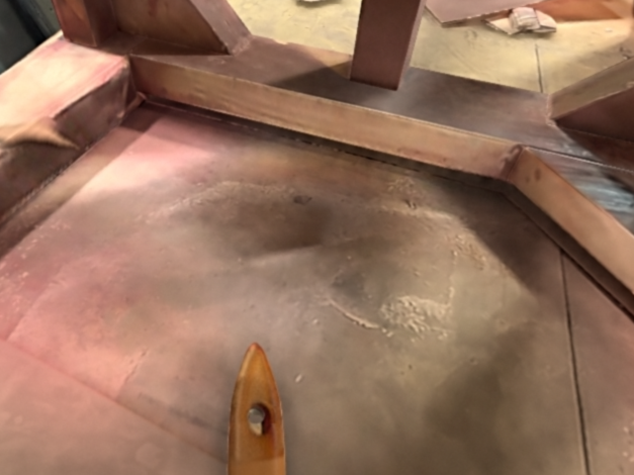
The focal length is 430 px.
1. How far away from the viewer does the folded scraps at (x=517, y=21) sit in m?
I'd estimate 0.440 meters.
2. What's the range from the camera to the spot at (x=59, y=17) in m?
I'd estimate 0.287 meters.
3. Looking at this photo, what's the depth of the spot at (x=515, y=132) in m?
0.262 meters or so.
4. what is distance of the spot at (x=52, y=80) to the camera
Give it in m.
0.260 meters.
